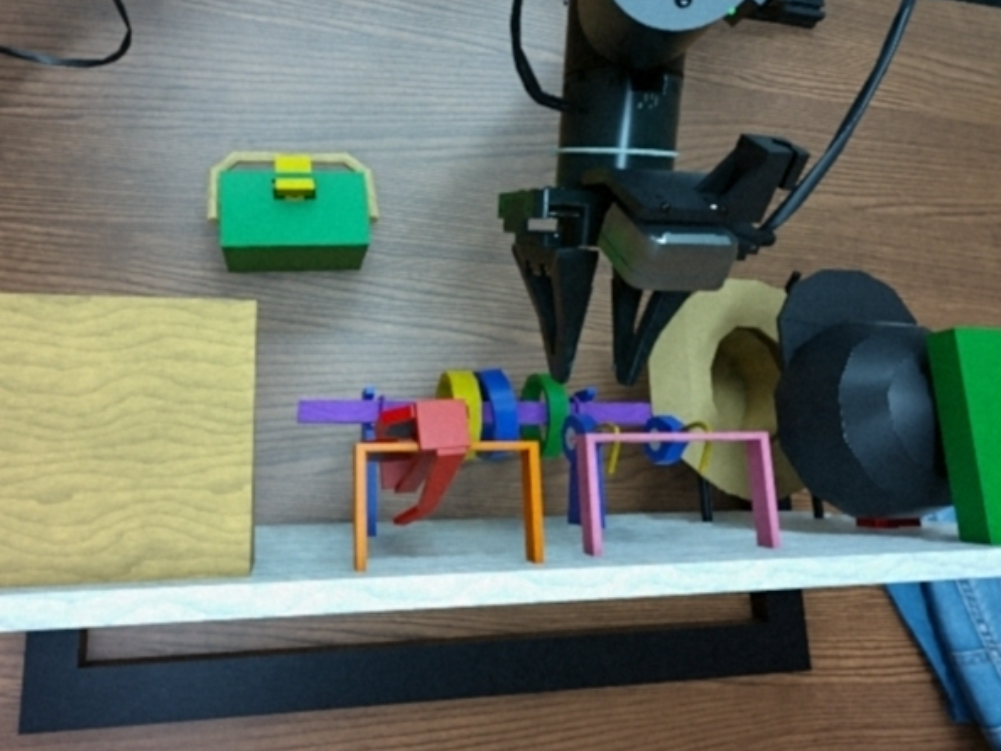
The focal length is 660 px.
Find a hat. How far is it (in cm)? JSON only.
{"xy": [887, 416], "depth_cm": 34.9}
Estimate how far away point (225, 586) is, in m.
0.24
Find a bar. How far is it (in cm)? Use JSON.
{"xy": [336, 414], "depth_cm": 42.6}
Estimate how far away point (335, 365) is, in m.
0.55
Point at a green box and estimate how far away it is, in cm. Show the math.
Location: (286, 233)
Opposite edges: (208, 212), (377, 212)
Size in the image = 377 − 208 = 169 px
Physical size ≈ 12.8 cm
Distance = focal length × physical size ÷ size in the image = 660 × 12.8 ÷ 169 = 50.0 cm
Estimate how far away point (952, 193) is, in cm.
70.3
